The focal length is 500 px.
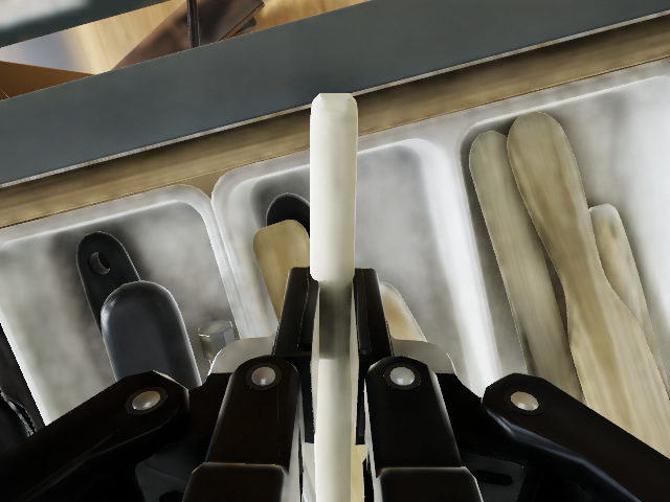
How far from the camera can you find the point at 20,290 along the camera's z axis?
0.21 meters

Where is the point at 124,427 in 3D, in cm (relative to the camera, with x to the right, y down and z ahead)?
(-3.1, 2.6, 7.5)

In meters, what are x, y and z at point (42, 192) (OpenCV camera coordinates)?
(-0.087, -0.017, 0.150)

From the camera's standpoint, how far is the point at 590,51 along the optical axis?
0.461 ft

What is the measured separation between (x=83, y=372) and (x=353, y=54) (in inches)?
7.95

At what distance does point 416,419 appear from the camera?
0.247ft

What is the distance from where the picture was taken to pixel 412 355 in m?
0.10

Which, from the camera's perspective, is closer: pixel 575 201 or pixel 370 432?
pixel 370 432

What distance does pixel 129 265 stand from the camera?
23.2 centimetres

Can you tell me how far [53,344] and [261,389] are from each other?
0.18 meters

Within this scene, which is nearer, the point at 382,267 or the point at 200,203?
the point at 200,203

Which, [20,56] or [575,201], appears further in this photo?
[20,56]

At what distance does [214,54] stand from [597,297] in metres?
0.19

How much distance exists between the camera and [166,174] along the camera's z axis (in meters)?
0.15

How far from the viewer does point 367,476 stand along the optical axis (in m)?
0.09

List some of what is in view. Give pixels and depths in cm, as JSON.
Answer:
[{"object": "wooden utensil", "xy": [544, 329], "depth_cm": 23.2}]

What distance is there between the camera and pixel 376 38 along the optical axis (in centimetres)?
11.6

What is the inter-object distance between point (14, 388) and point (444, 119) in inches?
8.65
